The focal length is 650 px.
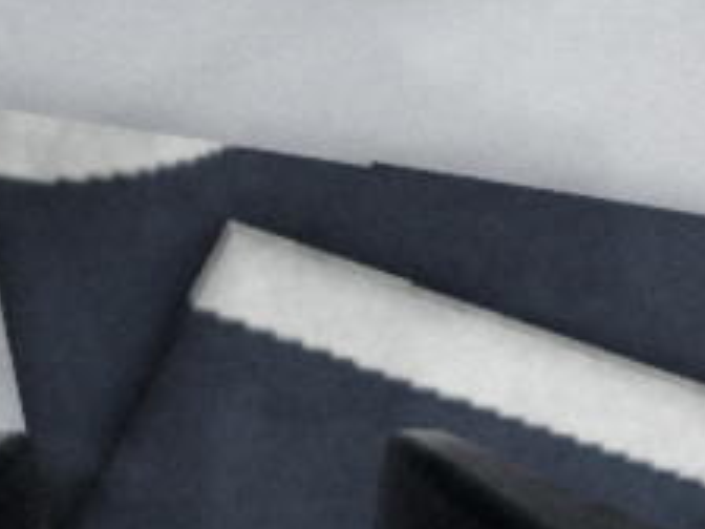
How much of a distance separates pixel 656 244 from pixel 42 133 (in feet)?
0.31

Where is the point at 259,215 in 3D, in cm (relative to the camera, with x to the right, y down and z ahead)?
(-1.5, -0.7, 10.1)

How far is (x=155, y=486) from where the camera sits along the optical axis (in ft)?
0.35

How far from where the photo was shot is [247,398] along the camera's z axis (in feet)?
0.34

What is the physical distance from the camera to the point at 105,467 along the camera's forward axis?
0.10 metres

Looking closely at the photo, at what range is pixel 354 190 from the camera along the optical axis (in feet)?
0.34

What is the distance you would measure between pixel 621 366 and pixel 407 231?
4.0cm

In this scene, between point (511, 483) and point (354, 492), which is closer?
point (511, 483)

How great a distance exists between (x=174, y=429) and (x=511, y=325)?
5.6cm

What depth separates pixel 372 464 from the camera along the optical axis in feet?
0.36

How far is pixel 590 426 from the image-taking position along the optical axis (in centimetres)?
11.6

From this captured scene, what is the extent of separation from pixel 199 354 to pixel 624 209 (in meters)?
0.07

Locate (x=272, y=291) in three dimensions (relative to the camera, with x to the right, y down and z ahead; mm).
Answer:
(-13, 4, 100)

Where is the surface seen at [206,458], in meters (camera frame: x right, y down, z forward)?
(-0.025, 0.033, 0.106)

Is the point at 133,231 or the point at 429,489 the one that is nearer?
the point at 429,489

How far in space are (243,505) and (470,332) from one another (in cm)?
4.8

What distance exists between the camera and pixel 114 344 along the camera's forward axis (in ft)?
0.33

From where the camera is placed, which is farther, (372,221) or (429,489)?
(372,221)

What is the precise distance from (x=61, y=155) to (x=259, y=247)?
0.03 metres

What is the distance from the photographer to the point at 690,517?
4.91 inches

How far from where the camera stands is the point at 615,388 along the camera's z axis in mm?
115
